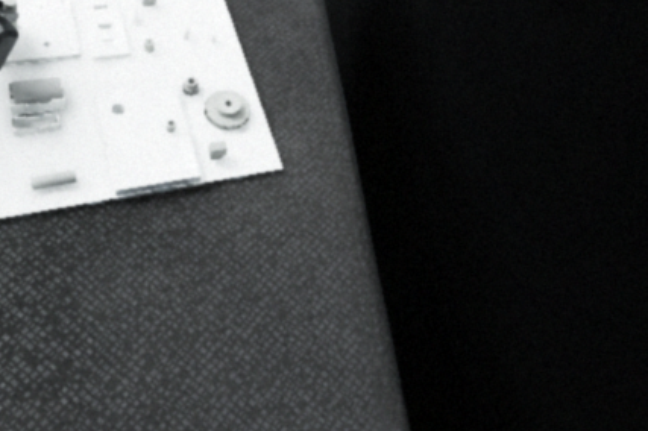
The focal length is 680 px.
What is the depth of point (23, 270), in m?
0.764
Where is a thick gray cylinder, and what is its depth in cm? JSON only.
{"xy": [41, 93], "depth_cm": 86.0}
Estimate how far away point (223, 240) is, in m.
0.838
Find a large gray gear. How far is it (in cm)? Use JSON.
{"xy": [216, 113], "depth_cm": 92.3}
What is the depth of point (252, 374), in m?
0.754
